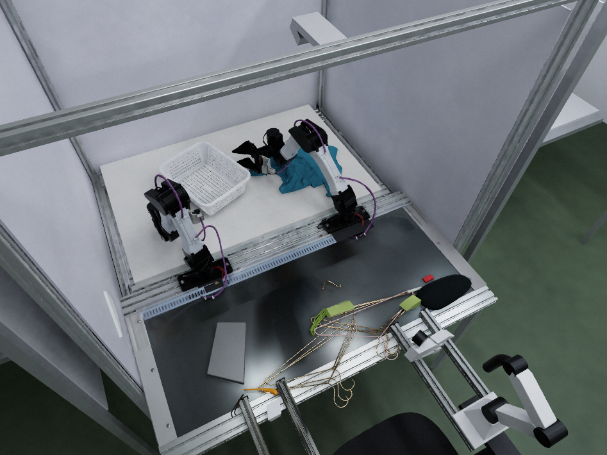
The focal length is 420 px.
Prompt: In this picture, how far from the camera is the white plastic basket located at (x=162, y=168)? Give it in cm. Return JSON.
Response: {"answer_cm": 180}

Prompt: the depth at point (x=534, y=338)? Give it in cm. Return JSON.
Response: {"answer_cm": 229}

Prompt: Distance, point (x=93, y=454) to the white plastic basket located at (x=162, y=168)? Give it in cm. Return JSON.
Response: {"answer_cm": 132}

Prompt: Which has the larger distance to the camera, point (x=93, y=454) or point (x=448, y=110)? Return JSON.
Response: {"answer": "point (x=93, y=454)"}

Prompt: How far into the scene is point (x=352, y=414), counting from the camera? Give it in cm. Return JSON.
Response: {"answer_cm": 203}

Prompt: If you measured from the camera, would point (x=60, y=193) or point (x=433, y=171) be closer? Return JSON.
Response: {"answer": "point (x=60, y=193)"}

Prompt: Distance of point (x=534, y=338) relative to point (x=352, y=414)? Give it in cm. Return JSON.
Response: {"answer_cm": 108}

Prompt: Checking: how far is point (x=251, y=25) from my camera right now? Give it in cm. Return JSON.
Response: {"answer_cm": 180}

